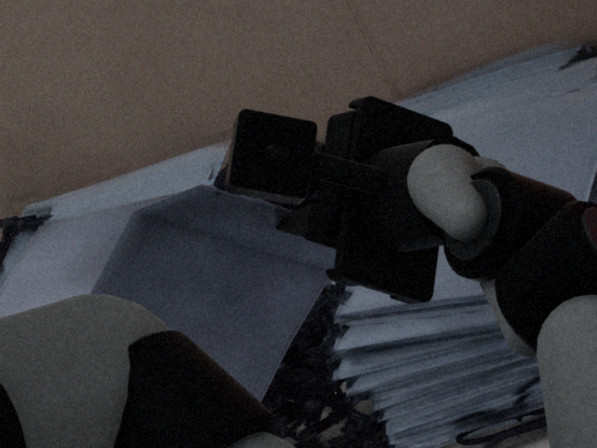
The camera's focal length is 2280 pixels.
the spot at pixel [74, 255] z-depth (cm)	161
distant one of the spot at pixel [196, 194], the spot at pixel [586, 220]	spot at pixel [196, 194]
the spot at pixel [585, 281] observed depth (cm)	107
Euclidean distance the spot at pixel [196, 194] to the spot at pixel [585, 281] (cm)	27
